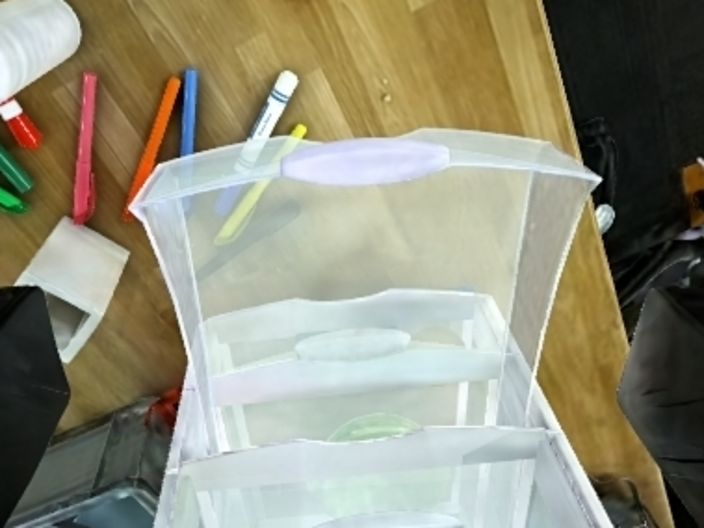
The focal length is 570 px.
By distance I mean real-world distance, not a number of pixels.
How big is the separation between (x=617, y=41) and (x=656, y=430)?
135.2cm

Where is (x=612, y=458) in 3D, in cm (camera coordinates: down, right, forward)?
(25.0, 33.4, 75.1)

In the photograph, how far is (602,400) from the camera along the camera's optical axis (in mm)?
692

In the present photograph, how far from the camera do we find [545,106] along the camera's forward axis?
492 millimetres

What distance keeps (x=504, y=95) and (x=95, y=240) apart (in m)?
0.380

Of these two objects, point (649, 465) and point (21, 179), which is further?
point (649, 465)

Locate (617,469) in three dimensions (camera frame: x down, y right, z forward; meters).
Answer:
(0.269, 0.347, 0.764)

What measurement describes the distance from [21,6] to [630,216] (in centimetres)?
143.3

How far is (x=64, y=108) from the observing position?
17.72 inches

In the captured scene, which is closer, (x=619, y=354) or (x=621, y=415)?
(x=619, y=354)

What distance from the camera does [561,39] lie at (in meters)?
1.211

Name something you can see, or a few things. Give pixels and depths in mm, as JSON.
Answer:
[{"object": "orange marker", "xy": [164, 106], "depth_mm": 448}, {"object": "pink marker", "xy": [86, 105], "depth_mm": 440}]

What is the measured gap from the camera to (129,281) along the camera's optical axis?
1.777ft

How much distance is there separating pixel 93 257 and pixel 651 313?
19.00 inches

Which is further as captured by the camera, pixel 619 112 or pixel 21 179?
pixel 619 112

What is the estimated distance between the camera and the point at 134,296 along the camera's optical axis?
1.809ft

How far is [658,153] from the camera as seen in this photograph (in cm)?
137.4

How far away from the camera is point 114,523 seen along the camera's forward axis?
0.720 m
